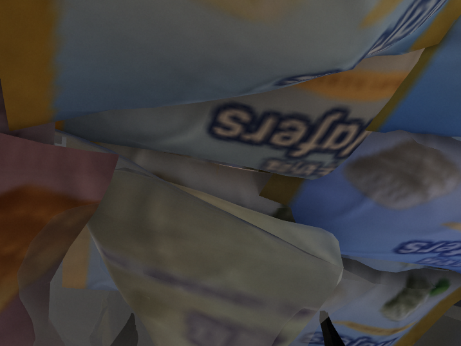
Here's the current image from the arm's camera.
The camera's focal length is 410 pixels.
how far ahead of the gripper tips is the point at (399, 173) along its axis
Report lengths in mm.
Close to 11 millimeters.
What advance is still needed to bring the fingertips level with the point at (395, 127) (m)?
I'd say 0.011 meters.
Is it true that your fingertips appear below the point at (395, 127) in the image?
Yes.
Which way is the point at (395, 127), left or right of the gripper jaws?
Right, judging by the image.
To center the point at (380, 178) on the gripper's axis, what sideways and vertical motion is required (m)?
Move 0.045 meters right and 0.043 meters up.
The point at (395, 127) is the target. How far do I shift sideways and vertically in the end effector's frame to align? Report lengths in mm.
It's 47 millimeters right and 59 millimeters up.
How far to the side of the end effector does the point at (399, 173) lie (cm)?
Around 5.0 centimeters right.
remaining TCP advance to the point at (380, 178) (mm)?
Approximately 11 millimeters.
